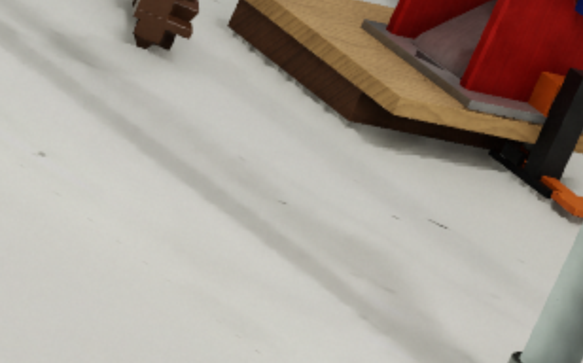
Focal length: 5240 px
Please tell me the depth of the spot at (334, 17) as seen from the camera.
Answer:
2.66 metres
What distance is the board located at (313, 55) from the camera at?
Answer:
2.62 metres
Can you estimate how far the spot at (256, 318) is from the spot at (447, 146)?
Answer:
0.43 metres
